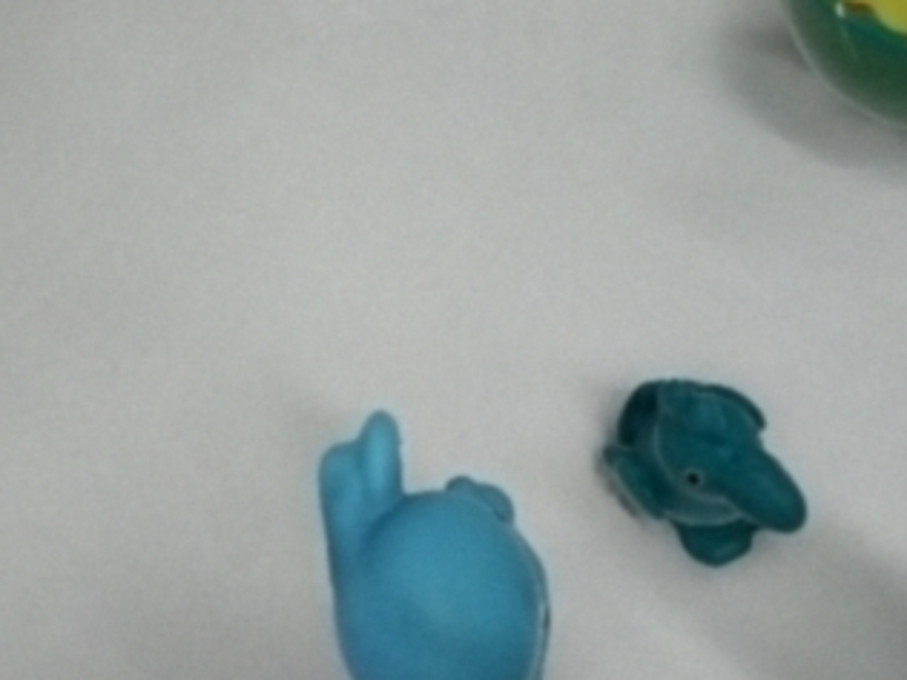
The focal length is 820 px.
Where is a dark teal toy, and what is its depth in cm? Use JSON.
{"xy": [678, 437], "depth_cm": 25.2}
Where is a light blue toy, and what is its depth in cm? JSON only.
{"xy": [431, 566], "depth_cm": 13.3}
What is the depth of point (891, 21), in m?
0.31
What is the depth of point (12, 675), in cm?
33.3
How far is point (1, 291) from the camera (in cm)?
41.9
